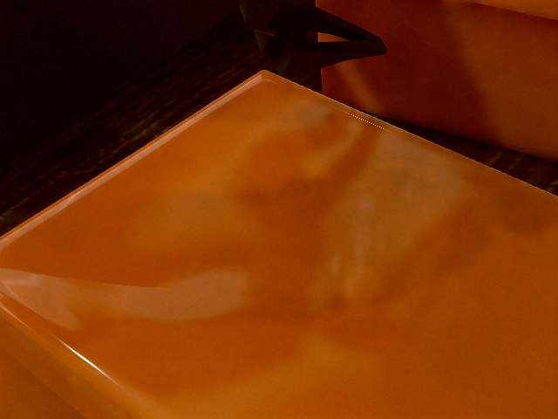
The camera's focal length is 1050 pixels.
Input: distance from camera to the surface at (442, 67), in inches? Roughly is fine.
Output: 34
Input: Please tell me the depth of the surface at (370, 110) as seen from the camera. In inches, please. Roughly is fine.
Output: 37
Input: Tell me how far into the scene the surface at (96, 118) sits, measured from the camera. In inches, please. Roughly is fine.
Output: 38
